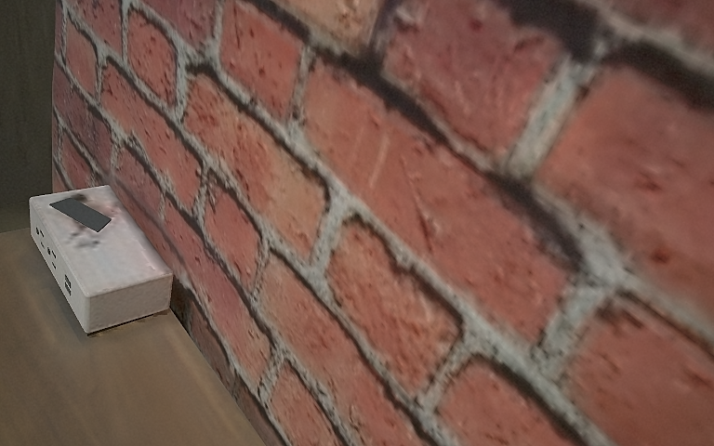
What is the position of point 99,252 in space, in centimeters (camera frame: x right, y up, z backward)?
(-21.3, -2.4, -50.3)

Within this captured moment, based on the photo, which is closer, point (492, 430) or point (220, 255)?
point (492, 430)

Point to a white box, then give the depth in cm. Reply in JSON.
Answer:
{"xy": [92, 251], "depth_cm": 50.2}

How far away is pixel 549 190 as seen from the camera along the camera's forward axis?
0.23 m

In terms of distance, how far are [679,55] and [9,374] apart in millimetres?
468

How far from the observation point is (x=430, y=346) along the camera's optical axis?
0.30 m

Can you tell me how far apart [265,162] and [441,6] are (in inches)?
6.78

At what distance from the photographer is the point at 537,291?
0.809 feet

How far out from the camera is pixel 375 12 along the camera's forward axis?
28.8cm

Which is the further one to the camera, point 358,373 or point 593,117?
point 358,373

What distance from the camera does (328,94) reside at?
0.33 m

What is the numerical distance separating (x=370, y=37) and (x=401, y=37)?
21mm

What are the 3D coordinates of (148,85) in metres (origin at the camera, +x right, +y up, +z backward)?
(-0.175, 0.116, -0.509)

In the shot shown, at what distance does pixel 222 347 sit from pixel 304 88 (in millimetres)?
255

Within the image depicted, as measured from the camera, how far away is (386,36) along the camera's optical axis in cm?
28.5

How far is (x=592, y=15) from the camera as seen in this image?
0.691ft

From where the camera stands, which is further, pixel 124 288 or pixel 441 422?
pixel 124 288

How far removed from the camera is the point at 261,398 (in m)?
0.46
